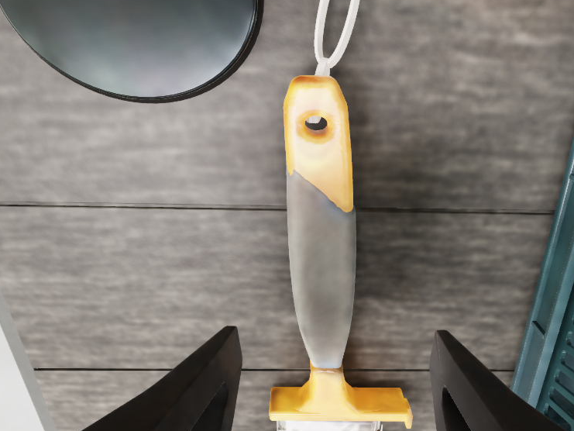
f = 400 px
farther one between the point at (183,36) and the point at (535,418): the point at (183,36)
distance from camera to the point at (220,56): 5.4 in
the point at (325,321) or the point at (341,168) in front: the point at (341,168)
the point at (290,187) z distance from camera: 5.1 in
